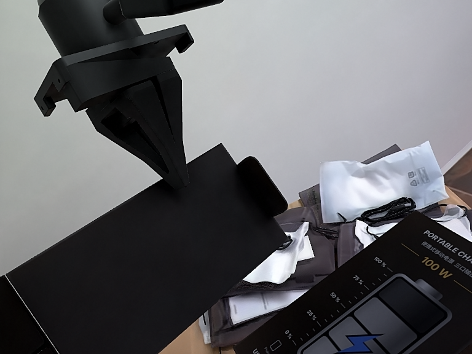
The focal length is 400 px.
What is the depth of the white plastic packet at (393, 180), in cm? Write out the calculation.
Actual size ≈ 18.8 cm
Edge pixels: (320, 195), (441, 171)
Size in the image = √((441 - 320)² + (195 - 171)²) = 123 px
Depth = focal length × actual size / size in the image = 400 × 18.8 / 123 = 61.1 cm
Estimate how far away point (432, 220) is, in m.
0.302
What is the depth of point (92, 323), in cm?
25.0
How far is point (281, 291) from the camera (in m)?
0.608
